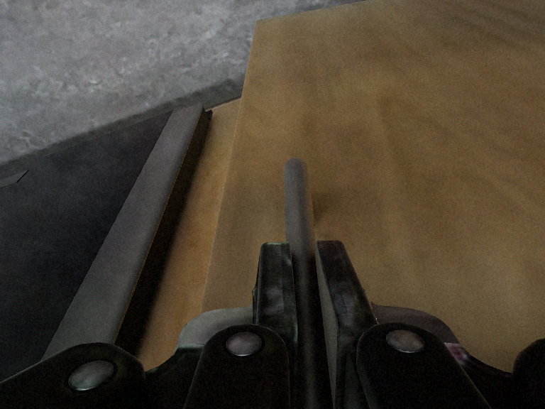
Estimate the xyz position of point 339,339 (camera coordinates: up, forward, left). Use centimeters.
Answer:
(-2.1, 6.4, -1.0)

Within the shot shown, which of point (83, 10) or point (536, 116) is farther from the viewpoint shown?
point (83, 10)

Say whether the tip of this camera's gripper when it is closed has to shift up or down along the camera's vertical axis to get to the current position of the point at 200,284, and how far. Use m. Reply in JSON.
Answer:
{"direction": "down", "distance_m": 0.036}

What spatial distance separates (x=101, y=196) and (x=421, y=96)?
0.30 meters

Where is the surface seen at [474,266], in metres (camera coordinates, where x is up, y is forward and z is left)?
(-0.019, 0.130, -0.063)

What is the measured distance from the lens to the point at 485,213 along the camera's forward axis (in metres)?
0.15

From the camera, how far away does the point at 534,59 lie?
263mm

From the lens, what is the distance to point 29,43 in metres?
0.64

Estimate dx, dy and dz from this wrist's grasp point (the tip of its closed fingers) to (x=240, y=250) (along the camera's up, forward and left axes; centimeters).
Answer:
(0.1, 5.4, 1.9)

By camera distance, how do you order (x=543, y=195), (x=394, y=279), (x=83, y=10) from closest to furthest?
(x=394, y=279) < (x=543, y=195) < (x=83, y=10)

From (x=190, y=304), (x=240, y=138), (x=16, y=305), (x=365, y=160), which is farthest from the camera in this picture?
(x=16, y=305)

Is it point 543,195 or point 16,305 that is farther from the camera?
point 16,305

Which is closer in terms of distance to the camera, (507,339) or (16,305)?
(507,339)

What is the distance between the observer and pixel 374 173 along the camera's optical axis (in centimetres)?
18.4

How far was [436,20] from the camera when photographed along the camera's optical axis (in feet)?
1.25

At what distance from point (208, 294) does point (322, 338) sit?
0.223ft

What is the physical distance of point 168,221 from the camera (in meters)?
0.34

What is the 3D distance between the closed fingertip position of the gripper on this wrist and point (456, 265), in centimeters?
6.0

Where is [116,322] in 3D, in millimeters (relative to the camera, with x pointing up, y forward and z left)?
(-68, 242, 91)

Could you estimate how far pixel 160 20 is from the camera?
618mm

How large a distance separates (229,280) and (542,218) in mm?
110

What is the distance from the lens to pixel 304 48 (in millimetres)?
375

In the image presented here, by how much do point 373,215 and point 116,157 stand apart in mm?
392

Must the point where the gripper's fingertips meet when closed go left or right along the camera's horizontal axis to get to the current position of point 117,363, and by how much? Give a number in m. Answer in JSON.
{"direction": "left", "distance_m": 0.026}

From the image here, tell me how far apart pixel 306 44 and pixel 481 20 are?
0.15 m

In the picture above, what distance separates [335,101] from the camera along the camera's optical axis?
0.26 metres

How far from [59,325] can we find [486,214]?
0.814 ft
